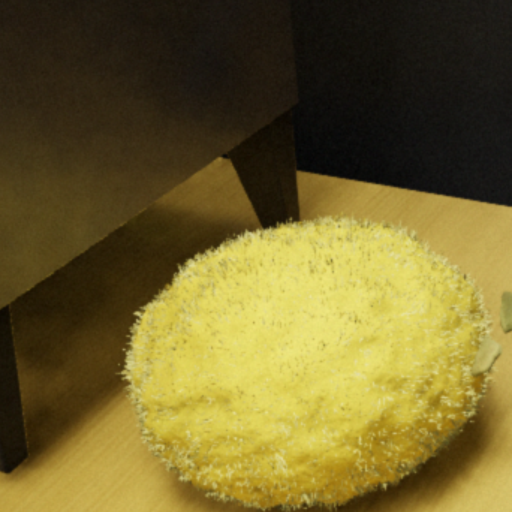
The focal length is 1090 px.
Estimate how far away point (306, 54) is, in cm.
84.6
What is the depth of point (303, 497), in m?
0.47
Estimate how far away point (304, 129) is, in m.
0.89
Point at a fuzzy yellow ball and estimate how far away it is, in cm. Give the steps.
Position in the image: (288, 324)
Edge pixels: (136, 425), (482, 299)
Size in pixels = √((482 − 136)² + (425 − 299)²) = 368 px
True size ≈ 16.6 cm
Depth = focal length × true size / size in pixels = 1090 × 16.6 / 368 = 49.2 cm
